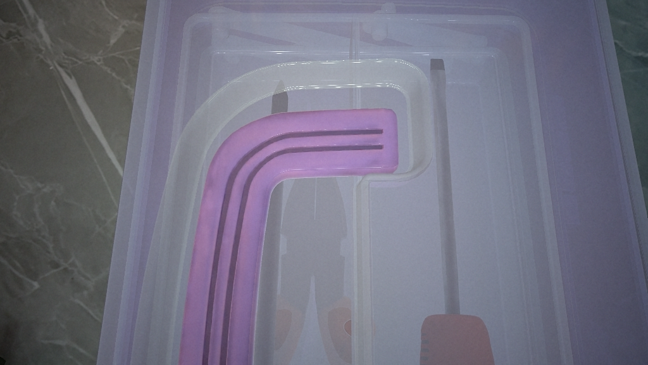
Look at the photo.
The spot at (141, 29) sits 27 cm from the camera.
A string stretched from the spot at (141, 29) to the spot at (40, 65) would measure 6 cm.
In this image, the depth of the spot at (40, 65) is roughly 26 cm.
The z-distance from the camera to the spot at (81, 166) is 25 cm.
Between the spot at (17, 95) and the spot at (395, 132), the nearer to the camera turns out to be the spot at (395, 132).
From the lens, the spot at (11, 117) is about 25 cm away.
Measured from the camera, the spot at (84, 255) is 23 cm away.
